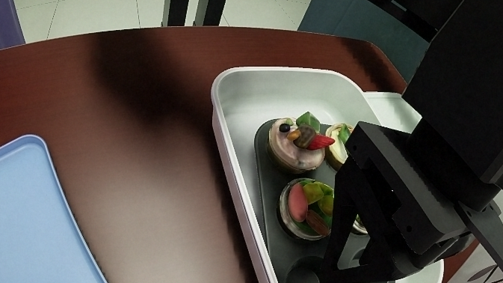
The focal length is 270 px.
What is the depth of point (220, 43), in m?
0.465
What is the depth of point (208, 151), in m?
0.343
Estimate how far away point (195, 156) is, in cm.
33.5
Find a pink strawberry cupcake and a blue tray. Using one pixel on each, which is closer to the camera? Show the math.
Pink strawberry cupcake: at (294, 140), depth ≈ 30.6 cm
Blue tray: at (12, 259), depth ≈ 20.7 cm
Compare the depths: 20.7 < 30.6
Closer to the camera: blue tray
